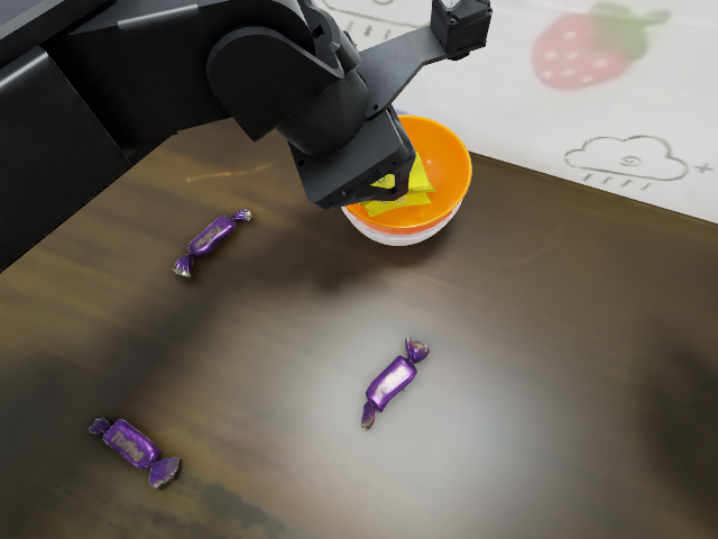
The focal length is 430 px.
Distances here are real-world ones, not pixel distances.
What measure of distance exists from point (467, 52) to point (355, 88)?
68mm

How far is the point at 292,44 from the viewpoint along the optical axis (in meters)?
0.18

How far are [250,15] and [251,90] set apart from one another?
3.0 centimetres

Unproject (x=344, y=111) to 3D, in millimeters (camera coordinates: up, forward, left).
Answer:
(87, 239, 8)

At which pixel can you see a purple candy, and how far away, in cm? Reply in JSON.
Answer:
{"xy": [392, 381], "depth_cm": 36.8}

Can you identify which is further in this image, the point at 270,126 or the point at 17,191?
the point at 270,126

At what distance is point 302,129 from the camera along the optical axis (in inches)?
9.31

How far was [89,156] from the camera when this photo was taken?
183 mm

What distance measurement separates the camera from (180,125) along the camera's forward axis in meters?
0.21

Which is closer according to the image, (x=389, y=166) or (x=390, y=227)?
(x=389, y=166)

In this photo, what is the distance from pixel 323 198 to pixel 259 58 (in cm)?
9.3

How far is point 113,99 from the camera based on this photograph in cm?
18.3

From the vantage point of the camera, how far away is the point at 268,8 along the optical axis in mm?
171

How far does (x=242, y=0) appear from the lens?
16.5 centimetres

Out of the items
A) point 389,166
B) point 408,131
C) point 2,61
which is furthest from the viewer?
point 408,131

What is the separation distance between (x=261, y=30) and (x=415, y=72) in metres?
0.10

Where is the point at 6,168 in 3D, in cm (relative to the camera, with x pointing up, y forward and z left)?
(3.7, 15.9, 12.9)

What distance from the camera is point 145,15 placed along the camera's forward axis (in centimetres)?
16.0
